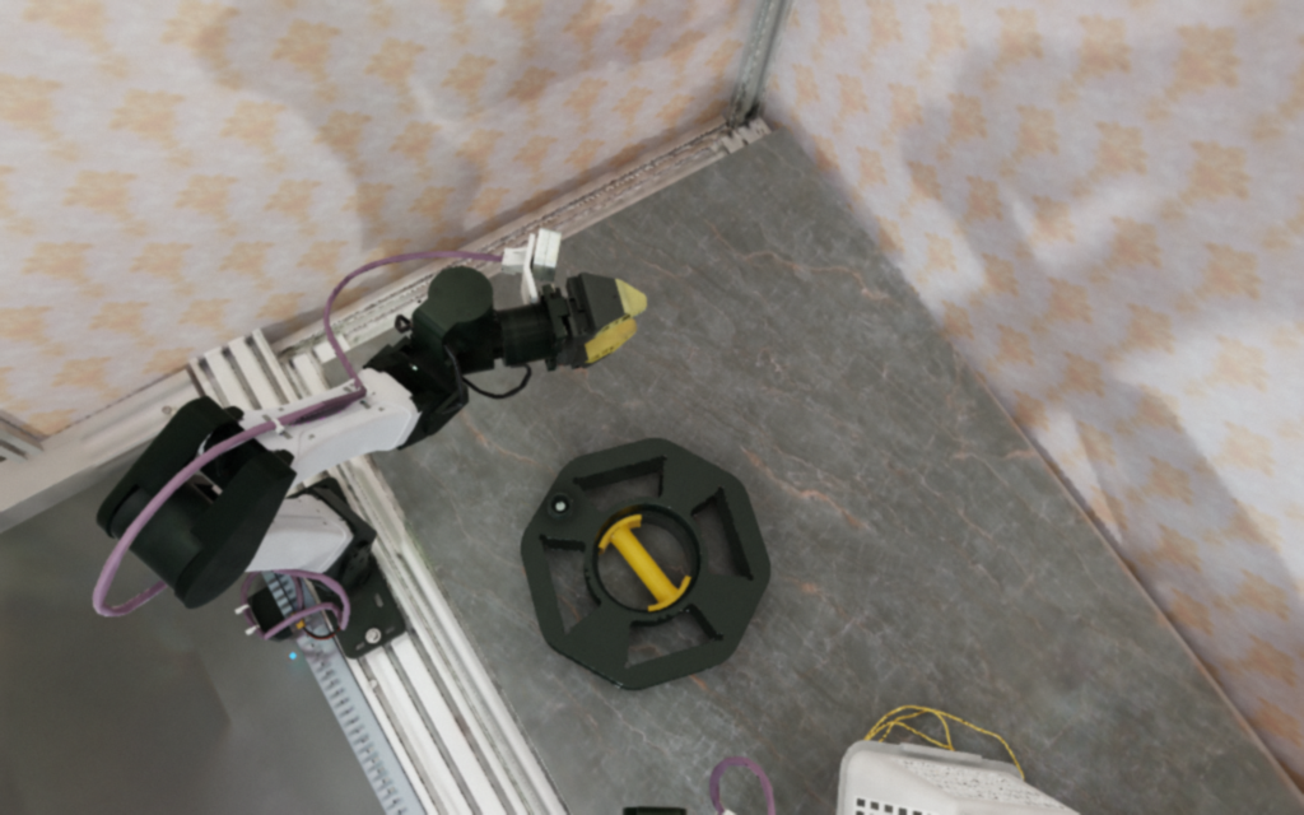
What is the width of the black cable reel @ (709,599)? I need it in centimetres. Round it.

26 centimeters

Along the viewing direction, how far away is the black cable reel @ (709,599)? I need it in centimetres. Round it.

100 centimeters

